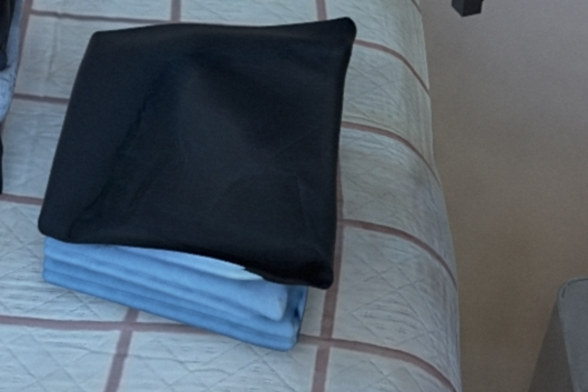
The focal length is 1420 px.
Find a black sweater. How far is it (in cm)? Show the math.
Pixel: (241, 198)
Edges: (62, 127), (338, 153)
Span in the image = √((338 - 62)² + (153 - 127)²) = 277 px
Real span ≈ 25.4 cm
Depth = focal length · real span / span in the image = 1420 · 25.4 / 277 = 130.2 cm
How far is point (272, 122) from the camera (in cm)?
132.5
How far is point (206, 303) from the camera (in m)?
1.237
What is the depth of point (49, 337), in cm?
123.6
